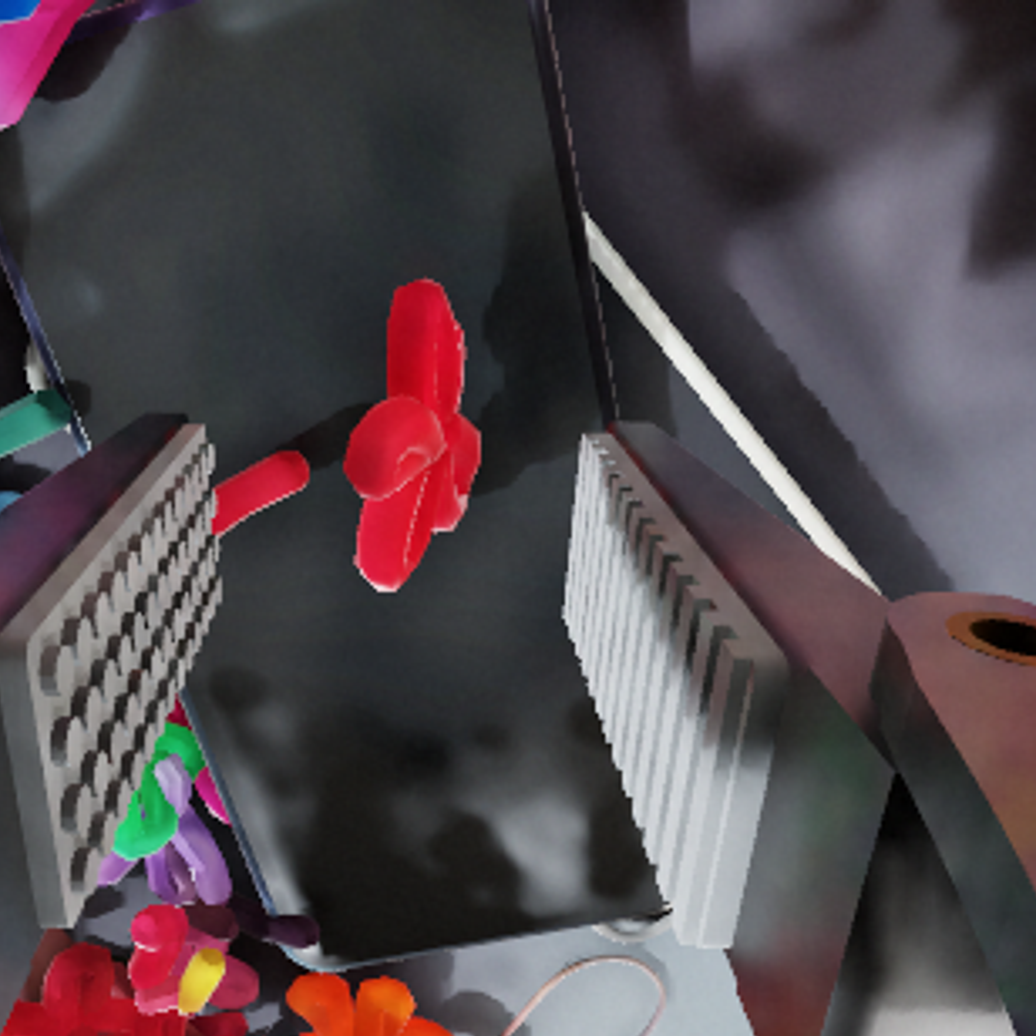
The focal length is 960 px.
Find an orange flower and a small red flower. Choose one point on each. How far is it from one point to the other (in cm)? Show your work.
Orange flower: at (381, 1034), depth ~ 21.0 cm
Small red flower: at (405, 445), depth ~ 11.0 cm
Gap across the image ~ 11.2 cm
Depth gap = 21.0 - 11.0 = 10.0 cm
Straight-line distance = sqrt(gap across the image**2 + depth gap**2) = sqrt(11.2**2 + 10.0**2) = 15.0 cm
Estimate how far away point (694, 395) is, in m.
0.151
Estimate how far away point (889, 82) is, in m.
0.142
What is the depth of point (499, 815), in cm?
17.3
